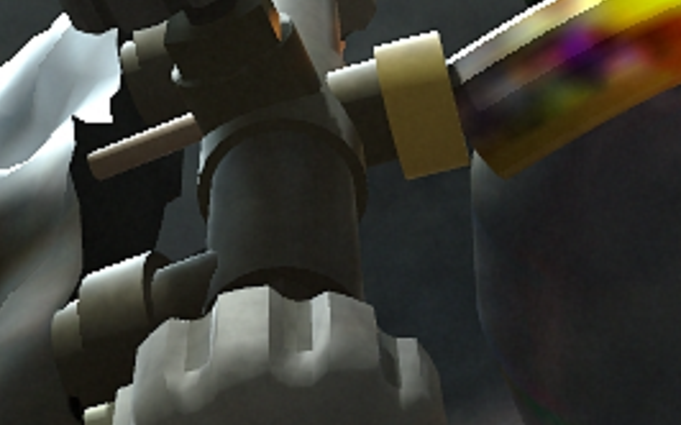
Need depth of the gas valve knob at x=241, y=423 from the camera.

10.6 centimeters

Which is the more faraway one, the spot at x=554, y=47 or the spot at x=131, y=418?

The spot at x=554, y=47

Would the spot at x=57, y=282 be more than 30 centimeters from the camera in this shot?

No

